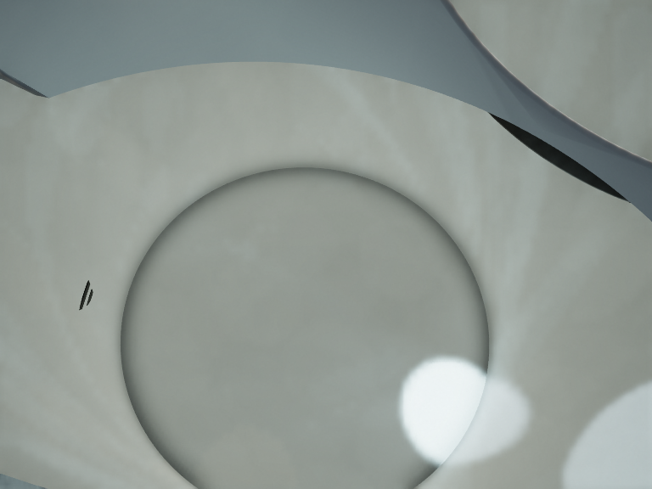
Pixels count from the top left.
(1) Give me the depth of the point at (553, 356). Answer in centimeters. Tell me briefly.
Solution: 9.4 cm or so.
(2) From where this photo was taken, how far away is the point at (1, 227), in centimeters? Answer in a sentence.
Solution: It's 8.0 cm away.
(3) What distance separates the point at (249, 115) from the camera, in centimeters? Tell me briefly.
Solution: 11.8 cm, roughly.
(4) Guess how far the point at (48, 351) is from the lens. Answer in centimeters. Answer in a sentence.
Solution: The camera is 8.5 cm from the point at (48, 351).
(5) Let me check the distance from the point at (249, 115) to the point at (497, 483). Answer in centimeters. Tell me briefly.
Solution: Just about 7.2 cm.
